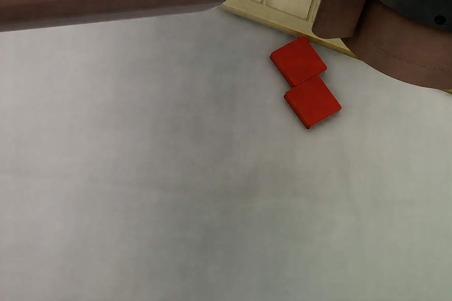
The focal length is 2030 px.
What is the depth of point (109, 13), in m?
0.66
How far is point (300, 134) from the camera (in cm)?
119.2
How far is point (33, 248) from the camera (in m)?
1.12
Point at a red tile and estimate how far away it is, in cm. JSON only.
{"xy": [306, 62], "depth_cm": 120.8}
